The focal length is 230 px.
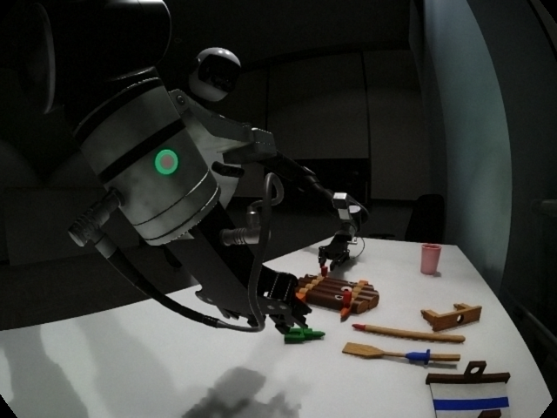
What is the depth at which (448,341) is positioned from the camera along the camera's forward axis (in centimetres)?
25.0

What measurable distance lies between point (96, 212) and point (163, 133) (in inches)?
1.87

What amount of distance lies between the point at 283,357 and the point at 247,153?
0.267 metres

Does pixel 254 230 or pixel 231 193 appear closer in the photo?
pixel 254 230

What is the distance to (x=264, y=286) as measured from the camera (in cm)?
18.1

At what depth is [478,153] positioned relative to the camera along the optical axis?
0.765 m

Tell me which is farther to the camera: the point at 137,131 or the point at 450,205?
the point at 450,205

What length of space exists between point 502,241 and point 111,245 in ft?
3.277

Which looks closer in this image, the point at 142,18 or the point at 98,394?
the point at 142,18

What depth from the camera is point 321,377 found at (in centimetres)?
22.9

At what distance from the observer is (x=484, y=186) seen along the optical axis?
2.362 feet

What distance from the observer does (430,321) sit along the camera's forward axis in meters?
0.315

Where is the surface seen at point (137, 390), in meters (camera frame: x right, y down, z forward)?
(-0.162, 0.207, 0.169)

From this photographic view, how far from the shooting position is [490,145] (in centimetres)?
63.3

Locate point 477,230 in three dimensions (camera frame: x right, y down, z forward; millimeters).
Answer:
(920, 99, 784)

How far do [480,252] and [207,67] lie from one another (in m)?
1.270

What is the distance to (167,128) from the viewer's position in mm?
95
